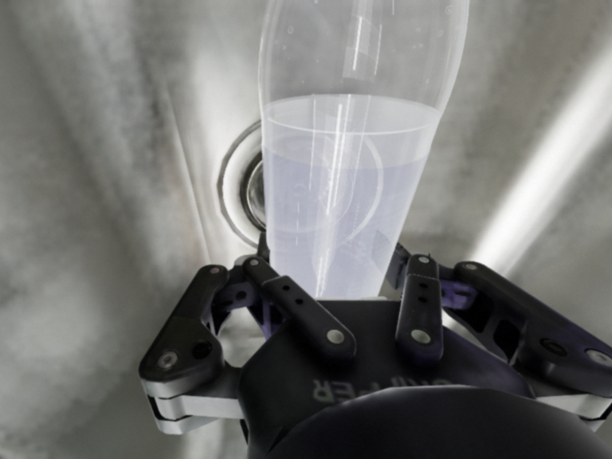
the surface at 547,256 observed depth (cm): 20
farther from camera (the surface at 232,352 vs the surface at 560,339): surface at 232,352
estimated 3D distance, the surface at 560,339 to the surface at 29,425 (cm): 18
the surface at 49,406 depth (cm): 9
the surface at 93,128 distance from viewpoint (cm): 11
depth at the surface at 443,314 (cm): 28
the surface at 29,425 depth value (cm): 8
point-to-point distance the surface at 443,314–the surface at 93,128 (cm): 32
